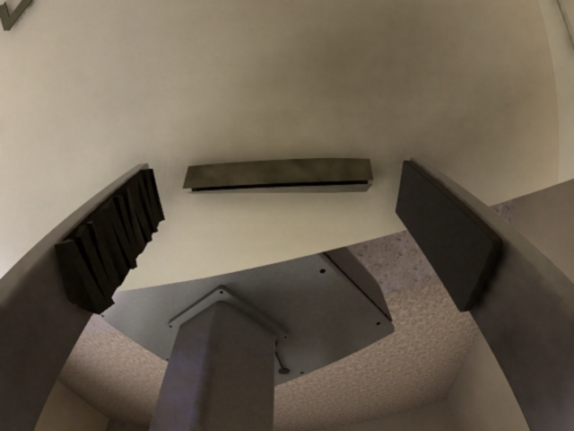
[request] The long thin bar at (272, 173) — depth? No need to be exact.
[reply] Roughly 9 cm.
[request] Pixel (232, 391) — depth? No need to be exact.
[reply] Roughly 34 cm.
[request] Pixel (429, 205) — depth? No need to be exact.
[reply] Roughly 7 cm.
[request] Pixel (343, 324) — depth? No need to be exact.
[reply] Roughly 52 cm.
